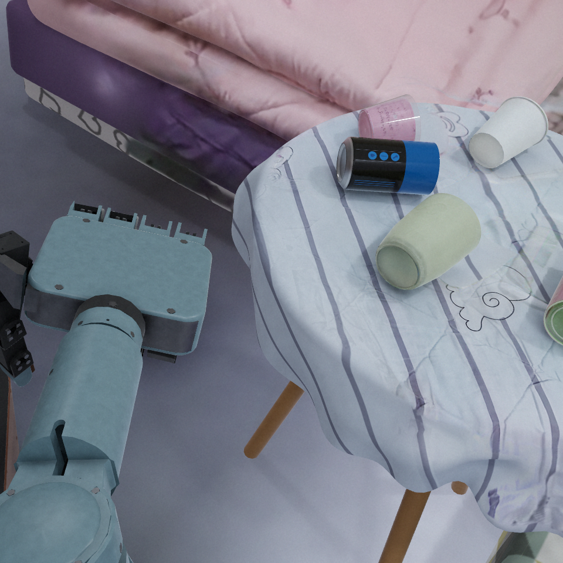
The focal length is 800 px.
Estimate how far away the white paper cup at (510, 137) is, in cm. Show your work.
Actual size ≈ 6.6 cm
Opposite edges: (495, 112), (519, 153)
Size in pixels = √((519 - 495)² + (153 - 112)²) = 48 px
Distance from the camera = focal length × actual size / size in pixels = 800 × 6.6 / 48 = 110.0 cm
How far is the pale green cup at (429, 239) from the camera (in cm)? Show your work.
Actual size ≈ 12.6 cm
Opposite edges: (383, 277), (470, 207)
Size in pixels = √((470 - 383)² + (277 - 207)²) = 112 px
Distance from the camera = focal length × actual size / size in pixels = 800 × 12.6 / 112 = 90.0 cm
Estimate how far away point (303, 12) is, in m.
1.703
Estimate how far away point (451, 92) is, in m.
1.571
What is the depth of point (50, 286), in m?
0.468
